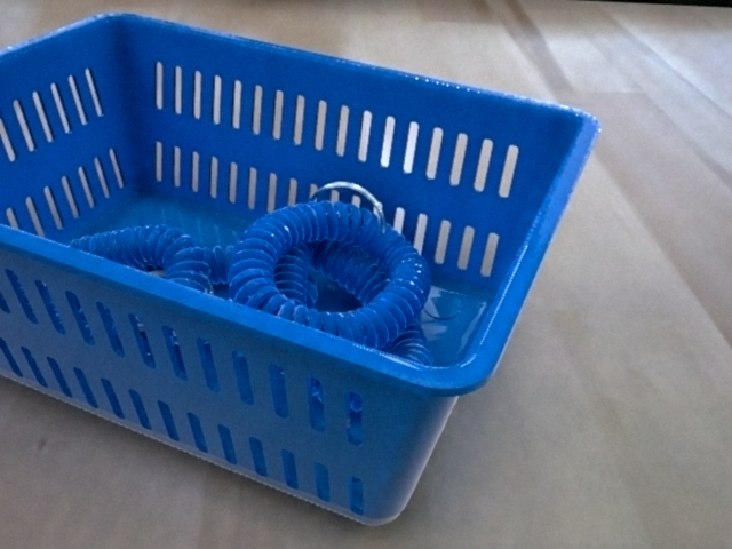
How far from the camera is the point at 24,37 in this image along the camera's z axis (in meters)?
0.38

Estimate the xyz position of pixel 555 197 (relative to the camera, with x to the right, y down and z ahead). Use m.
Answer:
(0.039, -0.016, 0.151)

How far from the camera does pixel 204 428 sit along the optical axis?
149mm

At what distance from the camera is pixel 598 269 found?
0.24 metres

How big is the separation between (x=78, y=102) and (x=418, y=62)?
0.17 m

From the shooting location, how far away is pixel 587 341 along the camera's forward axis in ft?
0.69

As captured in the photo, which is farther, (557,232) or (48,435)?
(557,232)

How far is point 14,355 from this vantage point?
164 millimetres

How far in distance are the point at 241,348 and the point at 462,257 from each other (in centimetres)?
12.8

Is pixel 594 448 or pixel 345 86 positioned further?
pixel 345 86

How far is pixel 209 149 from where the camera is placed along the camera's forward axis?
0.770ft

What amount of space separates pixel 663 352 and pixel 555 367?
0.110 feet

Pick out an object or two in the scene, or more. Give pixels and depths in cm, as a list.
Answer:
- blue ring (359, 323): 16.9 cm
- blue bin (404, 402): 11.4 cm

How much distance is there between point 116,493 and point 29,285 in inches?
1.93

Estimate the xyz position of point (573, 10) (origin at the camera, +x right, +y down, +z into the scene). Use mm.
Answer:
(136, -173, 486)

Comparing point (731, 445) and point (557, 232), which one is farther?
point (557, 232)

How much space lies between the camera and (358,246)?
20.3cm

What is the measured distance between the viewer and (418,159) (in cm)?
20.9
